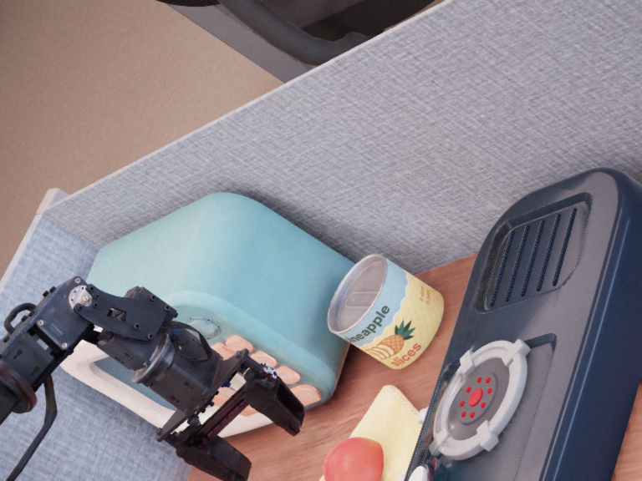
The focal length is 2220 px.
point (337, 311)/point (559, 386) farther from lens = point (337, 311)
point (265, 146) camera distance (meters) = 1.6
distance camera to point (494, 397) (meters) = 1.4
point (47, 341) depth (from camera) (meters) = 1.5
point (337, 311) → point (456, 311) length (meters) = 0.1
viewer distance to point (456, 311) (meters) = 1.6
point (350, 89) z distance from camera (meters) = 1.5
